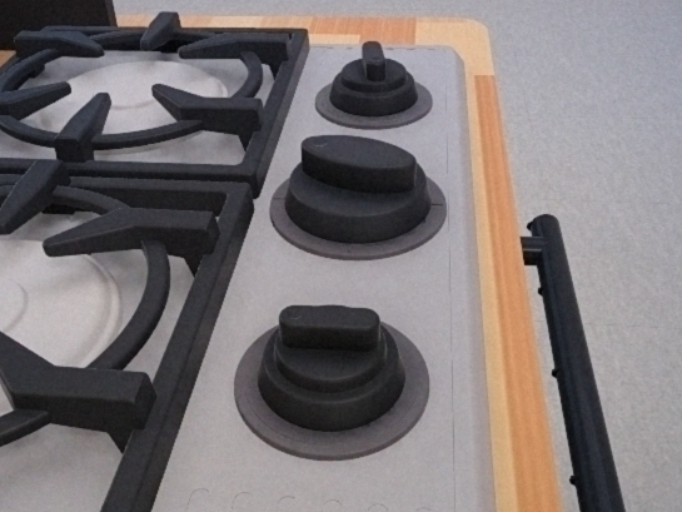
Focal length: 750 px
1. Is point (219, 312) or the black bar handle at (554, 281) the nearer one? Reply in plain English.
Between point (219, 312) and the black bar handle at (554, 281), the one closer to the camera is point (219, 312).
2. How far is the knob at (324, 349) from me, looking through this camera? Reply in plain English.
Seen from the camera, the knob at (324, 349) lies at a depth of 17.5 cm.
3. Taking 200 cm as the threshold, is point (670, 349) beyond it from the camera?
No.
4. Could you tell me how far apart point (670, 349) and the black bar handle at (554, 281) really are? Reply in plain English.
distance from point (670, 349) to the black bar handle at (554, 281) is roughly 72.3 cm
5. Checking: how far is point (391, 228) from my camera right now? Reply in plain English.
From the viewpoint of this photo, point (391, 228) is 22.8 cm away.
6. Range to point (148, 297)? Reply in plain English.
Point (148, 297) is at a depth of 19.3 cm.
